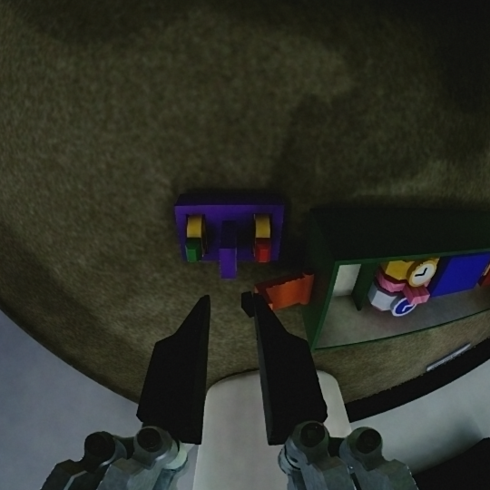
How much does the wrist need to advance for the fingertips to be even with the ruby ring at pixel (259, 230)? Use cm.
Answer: Estimated 4.0 centimeters.
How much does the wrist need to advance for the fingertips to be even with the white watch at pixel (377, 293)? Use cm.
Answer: Estimated 4.5 centimeters.
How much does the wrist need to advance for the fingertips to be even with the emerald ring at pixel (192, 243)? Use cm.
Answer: Estimated 3.2 centimeters.
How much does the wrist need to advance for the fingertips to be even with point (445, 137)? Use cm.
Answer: Estimated 5.5 centimeters.
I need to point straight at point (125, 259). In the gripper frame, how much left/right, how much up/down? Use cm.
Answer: The sideways and vertical offset from the gripper's axis to point (125, 259) is 8.7 centimeters to the left and 2.1 centimeters down.
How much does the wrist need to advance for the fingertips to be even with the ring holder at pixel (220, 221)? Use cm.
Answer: Estimated 4.8 centimeters.
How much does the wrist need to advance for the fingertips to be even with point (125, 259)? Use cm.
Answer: Estimated 7.3 centimeters.
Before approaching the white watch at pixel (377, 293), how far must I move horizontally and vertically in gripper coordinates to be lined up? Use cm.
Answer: Move the gripper 10.6 centimeters to the right and 3.5 centimeters down.
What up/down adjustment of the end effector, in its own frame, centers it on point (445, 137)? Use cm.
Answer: The up/down offset of point (445, 137) from the tool axis, in the end effector's frame, is 8.4 centimeters up.
